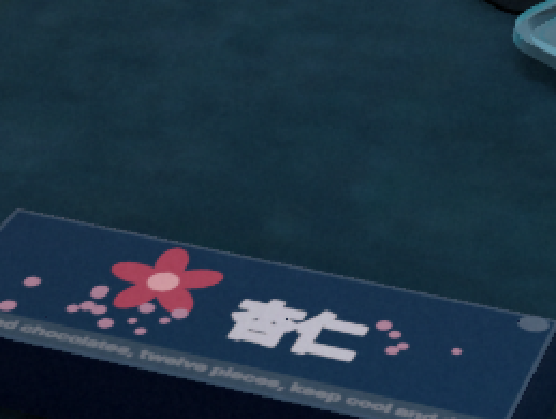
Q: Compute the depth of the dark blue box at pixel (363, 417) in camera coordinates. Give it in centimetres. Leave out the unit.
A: 47.9
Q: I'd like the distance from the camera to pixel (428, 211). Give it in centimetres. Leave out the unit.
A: 59.6
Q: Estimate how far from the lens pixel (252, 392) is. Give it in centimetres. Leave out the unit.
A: 49.0
